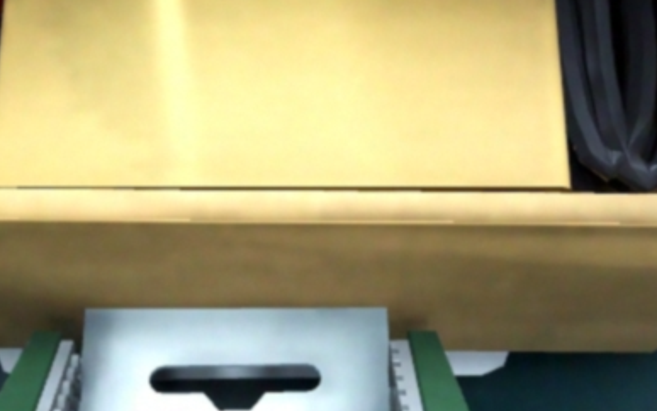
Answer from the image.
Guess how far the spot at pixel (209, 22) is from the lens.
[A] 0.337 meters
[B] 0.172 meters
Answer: [B]
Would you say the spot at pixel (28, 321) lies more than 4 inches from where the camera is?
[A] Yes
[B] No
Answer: [A]
